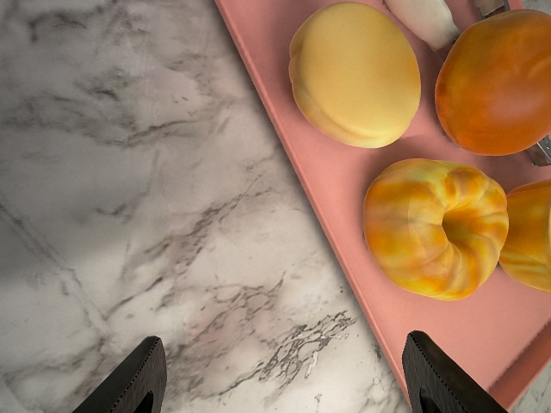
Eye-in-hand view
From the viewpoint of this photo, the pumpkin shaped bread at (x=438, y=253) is 7 inches away.
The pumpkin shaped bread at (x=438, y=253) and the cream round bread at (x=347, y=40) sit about 5 inches from each other.
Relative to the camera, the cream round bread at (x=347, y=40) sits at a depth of 7 inches.
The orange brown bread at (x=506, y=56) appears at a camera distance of 8 inches.
